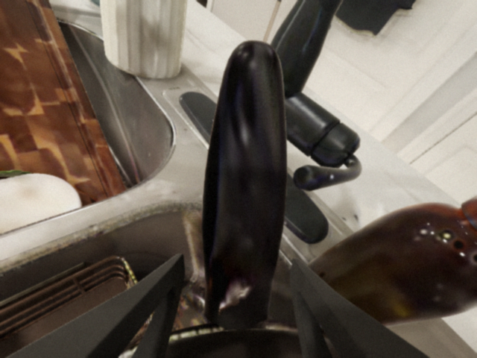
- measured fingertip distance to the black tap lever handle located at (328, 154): 11.5 centimeters
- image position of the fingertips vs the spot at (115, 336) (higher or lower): Higher
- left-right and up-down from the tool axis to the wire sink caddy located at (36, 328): Left: 17.0 centimeters, then down: 9.9 centimeters
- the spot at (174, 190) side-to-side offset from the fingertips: Left: 6.3 centimeters
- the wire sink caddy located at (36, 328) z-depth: 17.6 centimeters
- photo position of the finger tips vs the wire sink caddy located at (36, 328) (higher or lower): Higher
